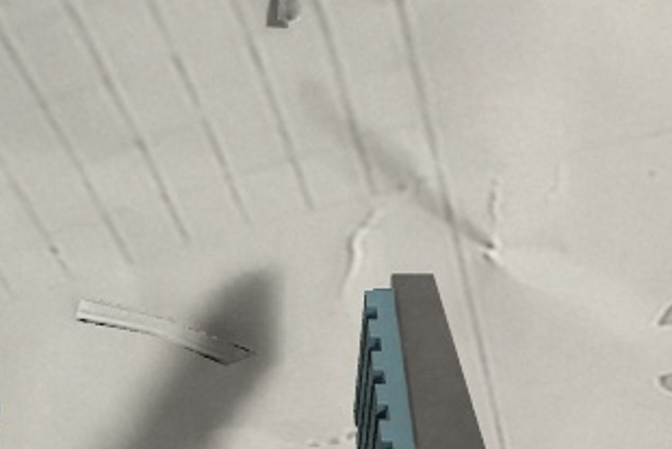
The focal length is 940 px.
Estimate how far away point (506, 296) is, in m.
0.153
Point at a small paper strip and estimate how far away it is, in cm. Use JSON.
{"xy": [165, 326], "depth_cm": 15.3}
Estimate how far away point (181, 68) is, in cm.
12.5
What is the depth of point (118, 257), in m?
0.145
